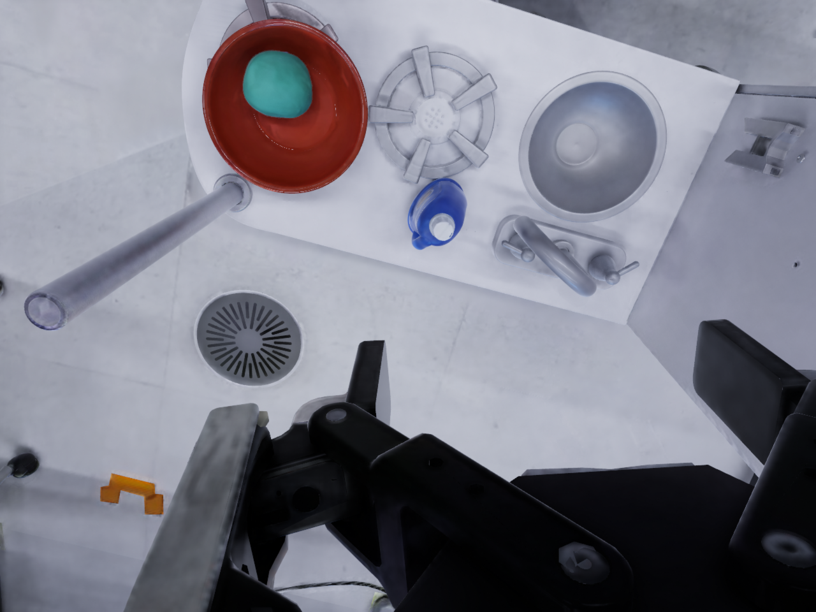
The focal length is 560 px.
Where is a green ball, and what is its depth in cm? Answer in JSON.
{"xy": [282, 79], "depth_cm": 52.4}
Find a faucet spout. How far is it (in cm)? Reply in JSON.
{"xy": [578, 273], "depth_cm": 51.4}
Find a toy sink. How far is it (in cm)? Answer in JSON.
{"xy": [568, 172], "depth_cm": 69.7}
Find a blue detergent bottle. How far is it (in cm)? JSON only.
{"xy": [432, 196], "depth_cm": 58.0}
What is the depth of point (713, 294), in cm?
55.7
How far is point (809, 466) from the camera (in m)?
0.08
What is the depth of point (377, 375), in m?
0.13
